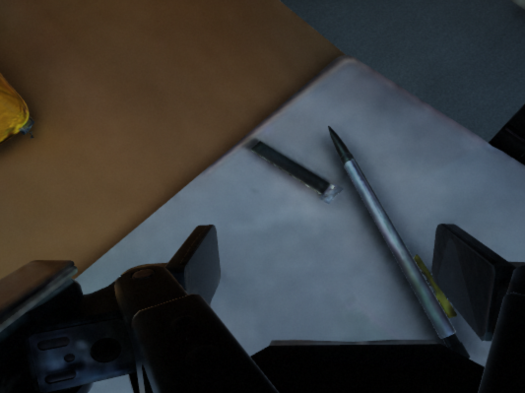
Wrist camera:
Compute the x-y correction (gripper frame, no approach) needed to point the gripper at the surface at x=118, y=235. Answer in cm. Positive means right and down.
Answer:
(-12.4, 2.6)
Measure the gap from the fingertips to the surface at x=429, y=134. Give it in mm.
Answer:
114
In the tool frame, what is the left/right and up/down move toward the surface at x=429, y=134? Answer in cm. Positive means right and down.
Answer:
(6.9, -3.6)
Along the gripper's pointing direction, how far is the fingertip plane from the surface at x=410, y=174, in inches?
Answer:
2.7
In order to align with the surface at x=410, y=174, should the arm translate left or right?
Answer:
right
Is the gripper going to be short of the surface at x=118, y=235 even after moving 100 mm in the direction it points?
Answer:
nope
